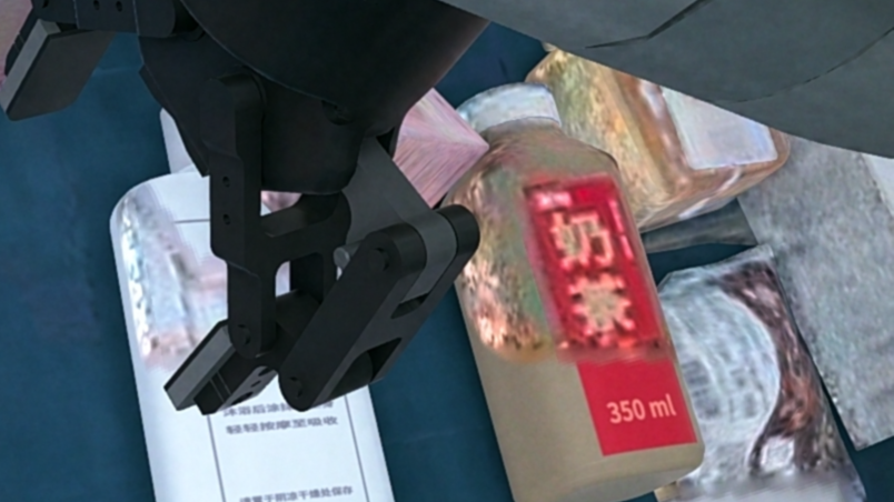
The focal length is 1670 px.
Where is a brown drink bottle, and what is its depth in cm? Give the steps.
Position in the image: (530, 339)
Edges: (512, 121), (617, 501)
Span in pixels = √((617 − 512)² + (501 − 121)²) = 394 px
Actual span ≈ 14.4 cm
Depth = focal length × actual span ÷ span in pixels = 1670 × 14.4 ÷ 394 = 61.0 cm
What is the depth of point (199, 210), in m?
0.566
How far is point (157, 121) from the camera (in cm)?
61.6
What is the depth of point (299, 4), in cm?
31.7
